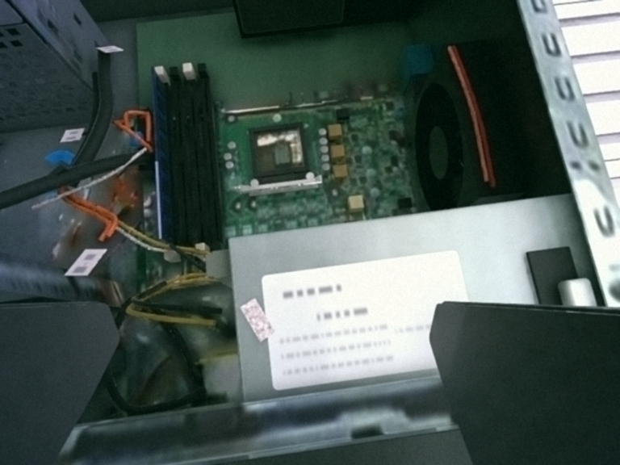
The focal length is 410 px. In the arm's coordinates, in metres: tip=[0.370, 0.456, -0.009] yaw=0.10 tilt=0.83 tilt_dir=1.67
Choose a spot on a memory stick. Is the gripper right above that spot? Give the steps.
Memory stick: pixel (162, 129)
Spot straight below the gripper: (288, 325)
Error right in the image ≈ -0.103 m
Error up in the image ≈ 0.148 m
Image right, in the arm's axes = (cos(yaw), sin(yaw)) = (cos(0.10), sin(0.10)) = (0.995, 0.100)
Image up, in the arm's axes = (-sin(yaw), cos(yaw)) = (-0.100, 0.995)
Move = error right · image right + error up · image up = -0.103 · (0.995, 0.100) + 0.148 · (-0.100, 0.995) = (-0.117, 0.137) m
Goal = tip + move = (0.370, 0.456) + (-0.117, 0.137) = (0.253, 0.593) m
Distance to move = √((-0.117)² + 0.137²) = 0.180 m
Lined up (within 0.02 m)? 0.180 ≥ 0.02, so no
